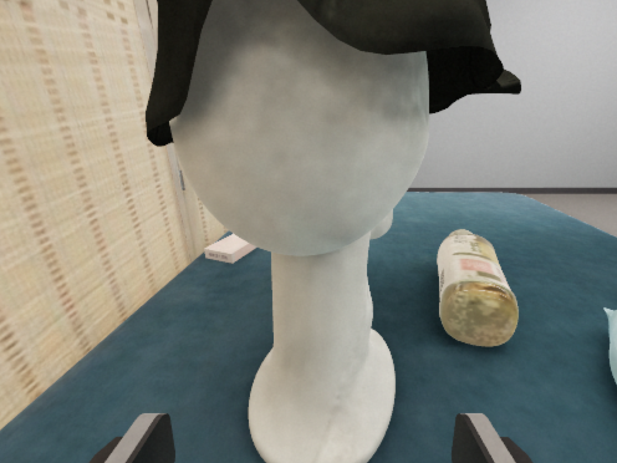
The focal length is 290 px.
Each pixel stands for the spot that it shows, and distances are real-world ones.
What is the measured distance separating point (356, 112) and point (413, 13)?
0.030 metres

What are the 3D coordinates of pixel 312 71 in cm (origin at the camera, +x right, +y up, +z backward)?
(0.2, 4.8, -8.6)

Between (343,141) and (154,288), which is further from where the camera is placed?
(154,288)

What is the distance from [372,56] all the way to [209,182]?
0.225ft

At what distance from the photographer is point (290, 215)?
4.15 inches

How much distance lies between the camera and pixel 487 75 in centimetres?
11.5

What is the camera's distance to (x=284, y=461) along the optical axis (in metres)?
0.177

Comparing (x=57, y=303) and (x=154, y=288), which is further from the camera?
(x=154, y=288)

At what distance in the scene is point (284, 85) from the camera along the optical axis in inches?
3.38

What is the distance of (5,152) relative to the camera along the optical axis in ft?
1.131

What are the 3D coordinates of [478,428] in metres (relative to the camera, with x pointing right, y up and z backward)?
(0.046, -0.053, -0.077)

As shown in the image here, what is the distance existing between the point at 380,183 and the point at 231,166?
0.054m

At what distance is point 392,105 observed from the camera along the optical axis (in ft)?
0.317

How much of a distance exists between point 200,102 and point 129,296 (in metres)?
0.516

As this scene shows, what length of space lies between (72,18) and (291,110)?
0.495m

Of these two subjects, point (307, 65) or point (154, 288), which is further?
point (154, 288)

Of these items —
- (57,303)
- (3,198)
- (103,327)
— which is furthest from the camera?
(103,327)

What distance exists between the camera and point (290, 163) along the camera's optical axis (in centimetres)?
9.3

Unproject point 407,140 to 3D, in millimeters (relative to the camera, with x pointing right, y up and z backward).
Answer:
(38, 35, -107)

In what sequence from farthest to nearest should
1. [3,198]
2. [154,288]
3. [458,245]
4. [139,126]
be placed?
[154,288] > [139,126] > [3,198] > [458,245]

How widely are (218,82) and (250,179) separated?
0.100 ft

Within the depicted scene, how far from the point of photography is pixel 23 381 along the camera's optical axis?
1.243ft

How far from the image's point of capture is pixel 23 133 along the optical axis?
0.358m
